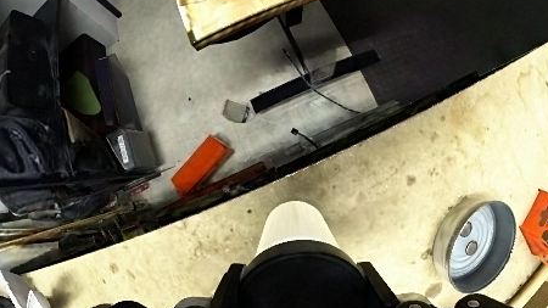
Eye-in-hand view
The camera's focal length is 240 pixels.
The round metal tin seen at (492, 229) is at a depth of 175 mm.
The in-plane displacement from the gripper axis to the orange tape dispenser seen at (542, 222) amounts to 301 mm to the right and 34 mm down.
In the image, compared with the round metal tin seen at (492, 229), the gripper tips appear lower.
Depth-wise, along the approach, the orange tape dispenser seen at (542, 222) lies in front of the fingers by 70 mm.
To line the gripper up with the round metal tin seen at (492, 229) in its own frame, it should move 202 mm to the right and 25 mm down.
